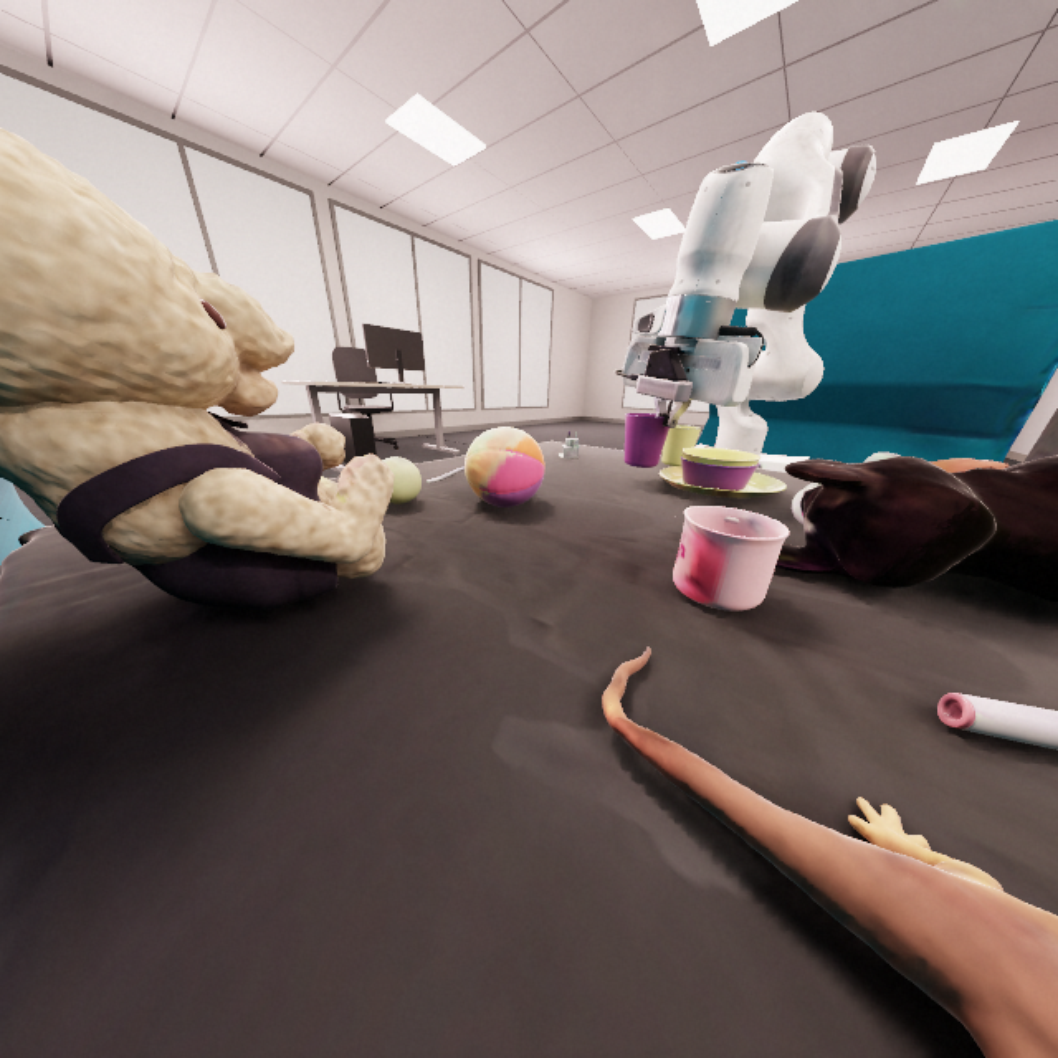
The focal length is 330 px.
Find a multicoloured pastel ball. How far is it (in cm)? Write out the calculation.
Location: (519, 475)
Opposite edges: (504, 426), (504, 507)
Size in pixels = 507 - 426 = 81 px
Real size: about 10.5 cm
Distance = focal length * real size / size in pixels = 330 * 10.5 / 81 = 42.8 cm
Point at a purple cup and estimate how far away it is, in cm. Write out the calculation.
Location: (642, 453)
Opposite edges: (647, 413), (647, 467)
Size in pixels = 467 - 413 = 54 px
Real size: about 8.8 cm
Distance = focal length * real size / size in pixels = 330 * 8.8 / 54 = 53.8 cm
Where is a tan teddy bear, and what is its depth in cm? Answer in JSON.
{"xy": [116, 334], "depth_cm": 13.7}
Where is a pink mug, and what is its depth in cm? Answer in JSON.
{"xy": [713, 562], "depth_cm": 24.0}
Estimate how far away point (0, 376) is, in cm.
12.6
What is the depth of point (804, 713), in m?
0.173
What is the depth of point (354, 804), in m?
0.131
